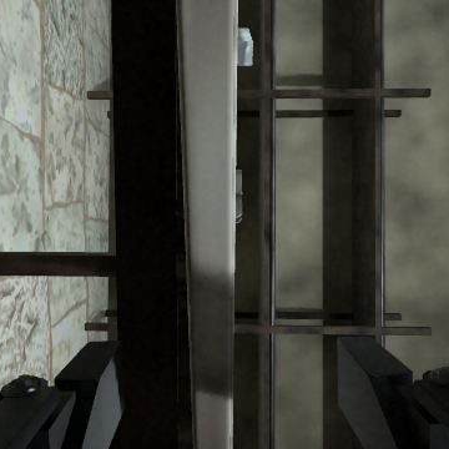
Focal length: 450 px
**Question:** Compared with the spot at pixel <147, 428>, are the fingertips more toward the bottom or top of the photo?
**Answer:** top

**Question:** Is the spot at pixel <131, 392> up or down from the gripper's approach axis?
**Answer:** down

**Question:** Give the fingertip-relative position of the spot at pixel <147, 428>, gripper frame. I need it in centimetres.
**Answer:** 3.5 centimeters to the left, 7.6 centimeters down and 11.6 centimeters forward

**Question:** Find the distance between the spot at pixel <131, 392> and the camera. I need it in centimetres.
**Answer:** approx. 21.5 centimeters

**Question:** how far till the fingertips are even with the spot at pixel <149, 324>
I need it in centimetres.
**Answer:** approx. 11.6 centimeters

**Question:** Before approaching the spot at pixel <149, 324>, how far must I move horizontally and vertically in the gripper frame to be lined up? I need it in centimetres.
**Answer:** 3.4 centimeters to the left and 2.5 centimeters down

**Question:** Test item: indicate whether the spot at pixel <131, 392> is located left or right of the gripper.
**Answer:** left

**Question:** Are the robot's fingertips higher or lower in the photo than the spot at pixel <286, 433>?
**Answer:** higher

